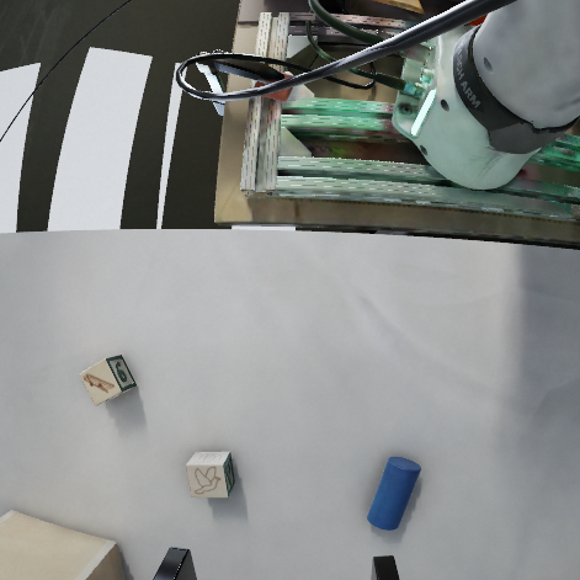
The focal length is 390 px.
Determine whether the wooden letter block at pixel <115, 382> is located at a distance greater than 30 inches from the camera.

No.

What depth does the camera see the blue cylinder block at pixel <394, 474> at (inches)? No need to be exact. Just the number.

11

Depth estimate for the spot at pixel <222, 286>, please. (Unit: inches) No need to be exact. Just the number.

12

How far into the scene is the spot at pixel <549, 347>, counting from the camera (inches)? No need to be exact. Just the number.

12

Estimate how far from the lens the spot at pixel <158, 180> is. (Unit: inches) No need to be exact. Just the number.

56

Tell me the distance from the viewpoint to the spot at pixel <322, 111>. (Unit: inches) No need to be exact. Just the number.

16

